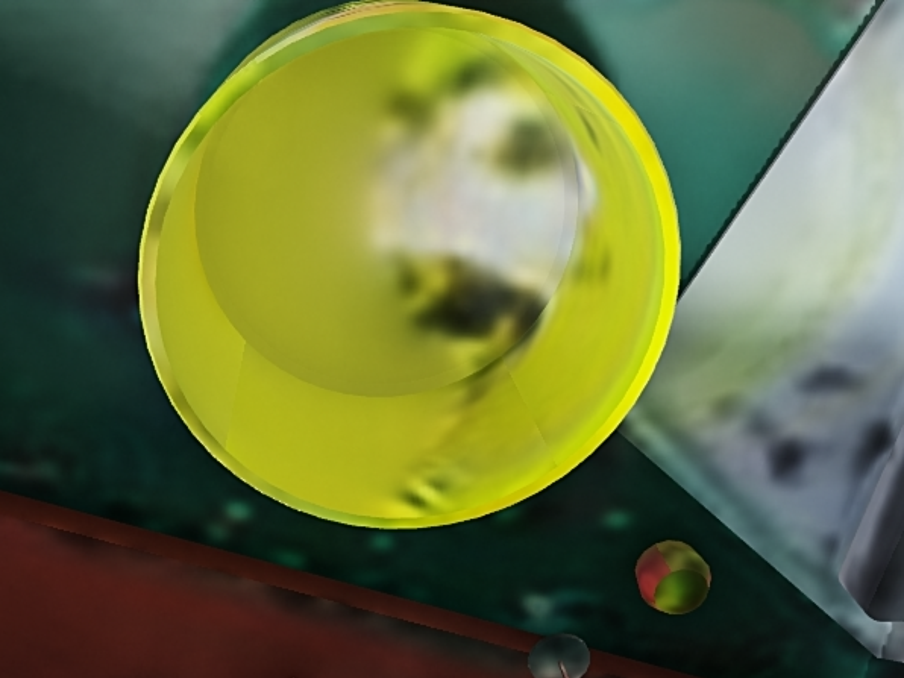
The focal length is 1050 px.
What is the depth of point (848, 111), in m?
0.097
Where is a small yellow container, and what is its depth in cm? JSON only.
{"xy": [437, 238], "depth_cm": 10.1}
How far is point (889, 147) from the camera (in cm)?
9.9
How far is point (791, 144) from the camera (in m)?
0.098
